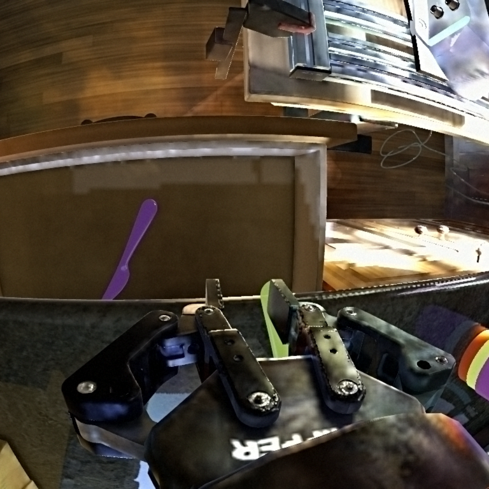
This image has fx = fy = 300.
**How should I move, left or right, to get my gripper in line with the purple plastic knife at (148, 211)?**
left

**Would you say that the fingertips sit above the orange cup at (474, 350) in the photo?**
yes

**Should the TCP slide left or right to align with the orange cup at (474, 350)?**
right

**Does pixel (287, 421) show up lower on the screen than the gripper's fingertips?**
yes

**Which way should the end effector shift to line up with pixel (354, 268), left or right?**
right

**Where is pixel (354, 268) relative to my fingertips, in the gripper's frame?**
right by 20.2 cm, down by 6.4 cm, forward by 20.5 cm

